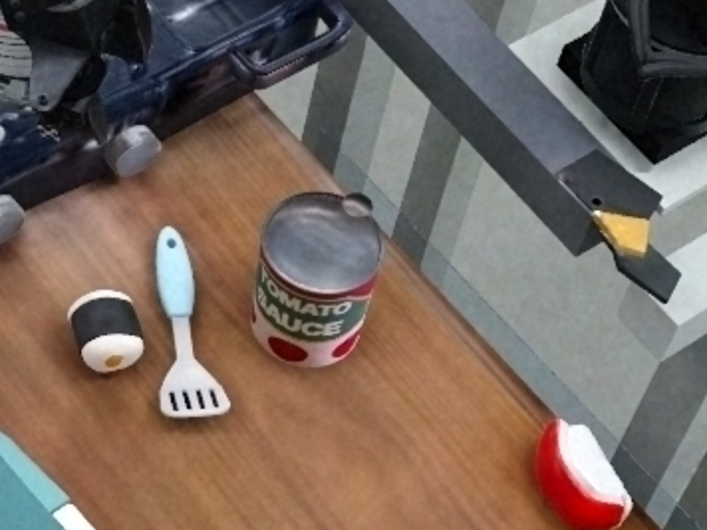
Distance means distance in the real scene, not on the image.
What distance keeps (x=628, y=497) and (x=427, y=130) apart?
2.426 ft

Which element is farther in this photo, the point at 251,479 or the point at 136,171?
the point at 136,171

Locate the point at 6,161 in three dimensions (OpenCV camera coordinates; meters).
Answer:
(-0.180, -0.054, 1.195)

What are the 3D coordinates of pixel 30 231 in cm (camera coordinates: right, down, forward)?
(-17.3, -1.8, 122.8)

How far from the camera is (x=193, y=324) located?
1.210 m

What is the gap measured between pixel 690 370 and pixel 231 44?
1.287ft

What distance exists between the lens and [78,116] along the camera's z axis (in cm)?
110.9

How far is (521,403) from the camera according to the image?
1.214 meters

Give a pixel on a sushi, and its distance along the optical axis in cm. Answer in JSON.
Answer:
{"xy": [112, 322], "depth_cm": 116.3}

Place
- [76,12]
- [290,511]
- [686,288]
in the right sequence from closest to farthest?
[76,12] → [290,511] → [686,288]

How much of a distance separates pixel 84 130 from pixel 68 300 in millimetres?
107

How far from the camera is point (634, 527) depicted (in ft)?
3.877

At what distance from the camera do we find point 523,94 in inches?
52.59

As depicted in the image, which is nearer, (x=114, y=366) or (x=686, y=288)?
(x=114, y=366)

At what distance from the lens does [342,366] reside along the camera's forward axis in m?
1.210

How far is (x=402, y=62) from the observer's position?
1.379 meters

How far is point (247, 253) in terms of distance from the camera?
1242mm

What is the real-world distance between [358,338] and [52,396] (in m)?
0.167

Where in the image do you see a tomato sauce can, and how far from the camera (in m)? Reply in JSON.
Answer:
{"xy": [320, 308], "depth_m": 1.157}
